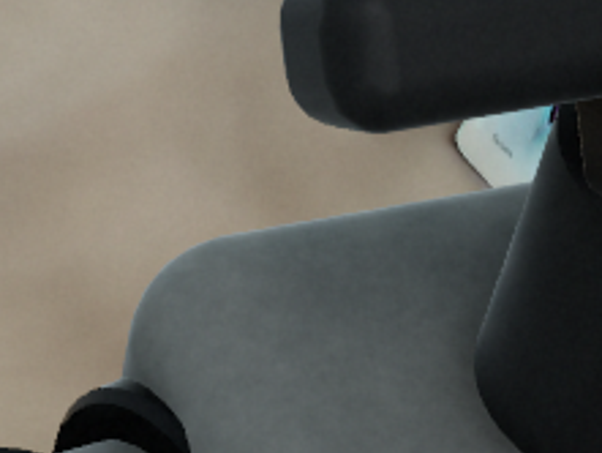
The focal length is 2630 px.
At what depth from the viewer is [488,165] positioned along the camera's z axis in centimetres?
137.3

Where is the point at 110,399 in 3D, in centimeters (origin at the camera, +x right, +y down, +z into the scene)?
(-4.7, 4.3, 65.1)

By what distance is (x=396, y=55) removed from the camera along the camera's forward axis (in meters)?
0.51

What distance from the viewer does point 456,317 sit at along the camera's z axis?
644 mm

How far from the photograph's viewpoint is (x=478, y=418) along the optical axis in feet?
2.06

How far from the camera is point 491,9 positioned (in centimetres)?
51.5

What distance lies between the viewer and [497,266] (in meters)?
0.66

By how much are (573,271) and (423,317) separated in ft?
0.25

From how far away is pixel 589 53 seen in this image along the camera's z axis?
523 mm

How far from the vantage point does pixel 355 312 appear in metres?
0.64

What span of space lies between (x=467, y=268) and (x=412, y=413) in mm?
47

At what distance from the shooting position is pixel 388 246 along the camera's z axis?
2.150 feet

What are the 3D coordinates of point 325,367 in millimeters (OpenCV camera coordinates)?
(6, 33, 629)

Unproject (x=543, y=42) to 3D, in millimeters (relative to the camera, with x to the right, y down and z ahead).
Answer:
(47, -36, 519)
